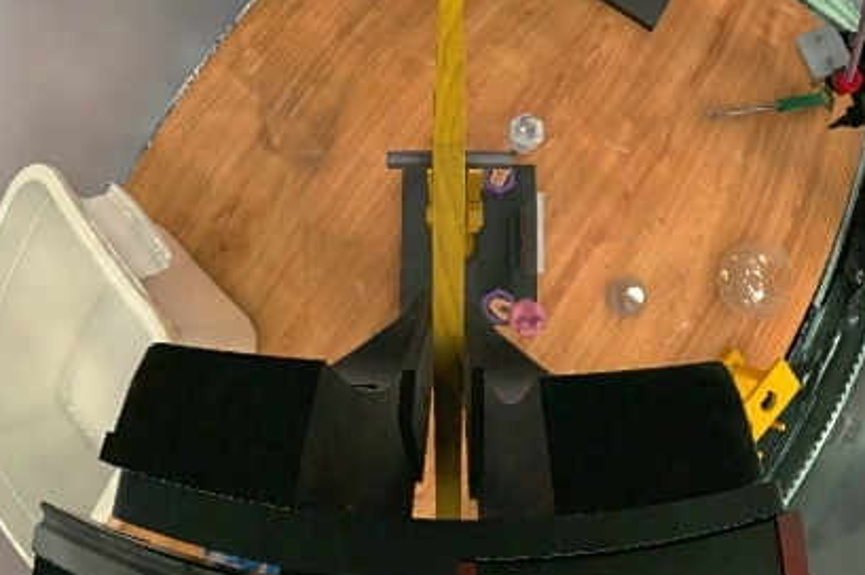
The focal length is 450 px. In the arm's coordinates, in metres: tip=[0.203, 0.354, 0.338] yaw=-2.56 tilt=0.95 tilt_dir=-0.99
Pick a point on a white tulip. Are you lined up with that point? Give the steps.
White tulip: pixel (519, 132)
Where the gripper would land if it went straight down: (454, 285)
Offset right in the picture ≈ 0.036 m
Offset up in the picture ≈ 0.088 m
Picture right, in the arm's axes = (cos(yaw), sin(yaw)) = (cos(-2.56), sin(-2.56)) = (-0.836, -0.549)
Picture up, in the arm's axes = (-sin(yaw), cos(yaw)) = (0.549, -0.836)
Move = offset right * picture right + offset up * picture up = 0.036 * (-0.836, -0.549) + 0.088 * (0.549, -0.836) = (0.018, -0.093) m
Target = tip + move = (0.203, 0.354) + (0.018, -0.093) = (0.221, 0.261) m
Length of the move = sqrt(0.018^2 + (-0.093)^2) = 0.095 m
Lined up (within 0.02 m)? 0.095 >= 0.02, so no
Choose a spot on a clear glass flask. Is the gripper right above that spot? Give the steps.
Clear glass flask: pixel (764, 275)
Where the gripper would land if it went straight down: (454, 285)
Offset right in the picture ≈ 0.280 m
Offset up in the picture ≈ 0.005 m
Picture right, in the arm's axes = (cos(yaw), sin(yaw)) = (cos(-2.56), sin(-2.56)) = (-0.836, -0.549)
Picture up, in the arm's axes = (-sin(yaw), cos(yaw)) = (0.549, -0.836)
Move = offset right * picture right + offset up * picture up = 0.280 * (-0.836, -0.549) + 0.005 * (0.549, -0.836) = (-0.231, -0.158) m
Target = tip + move = (0.203, 0.354) + (-0.231, -0.158) = (-0.028, 0.196) m
Length of the move = sqrt((-0.231)^2 + (-0.158)^2) = 0.280 m
Lined up (within 0.02 m)? 0.280 >= 0.02, so no
